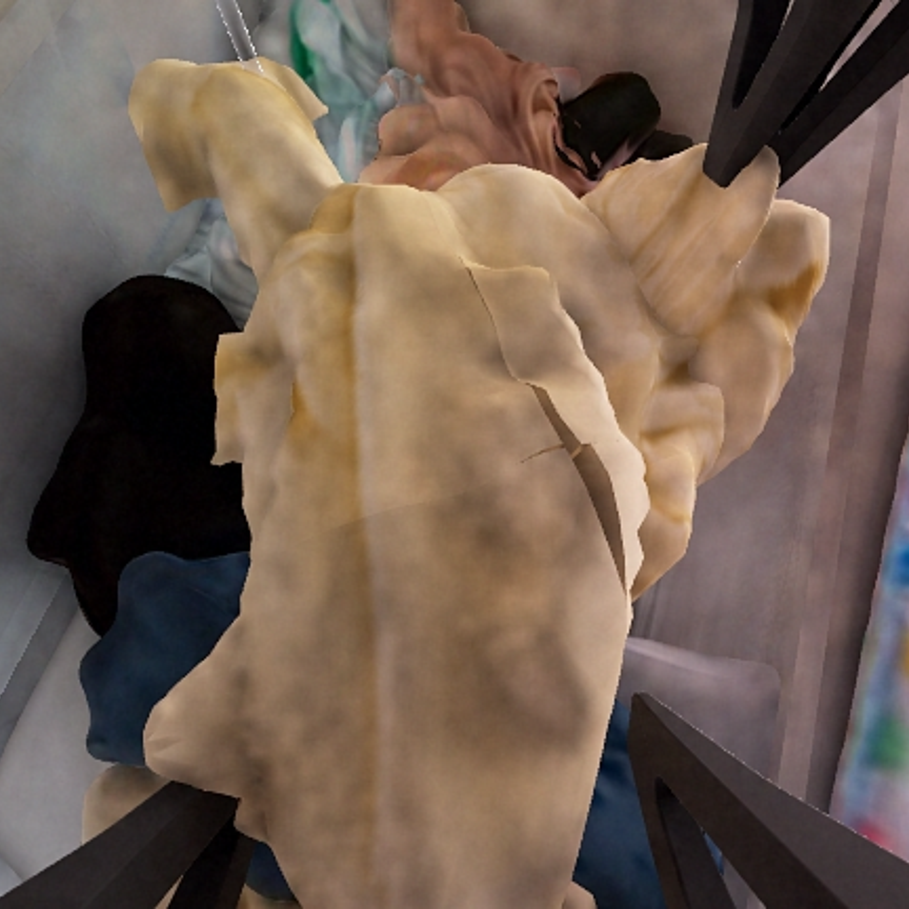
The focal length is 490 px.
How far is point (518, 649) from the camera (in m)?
0.07
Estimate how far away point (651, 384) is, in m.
0.12
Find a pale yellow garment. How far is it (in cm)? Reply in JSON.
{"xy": [375, 644], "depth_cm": 7.3}
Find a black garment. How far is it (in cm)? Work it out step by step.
Position in the image: (609, 108)
Edges: (589, 88), (633, 151)
Apparent size = sqrt((633 - 589)**2 + (151 - 88)**2) = 77 px
Real size ~ 4.6 cm
Depth = focal length * real size / apparent size = 490 * 4.6 / 77 = 29.3 cm
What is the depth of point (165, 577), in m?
0.18
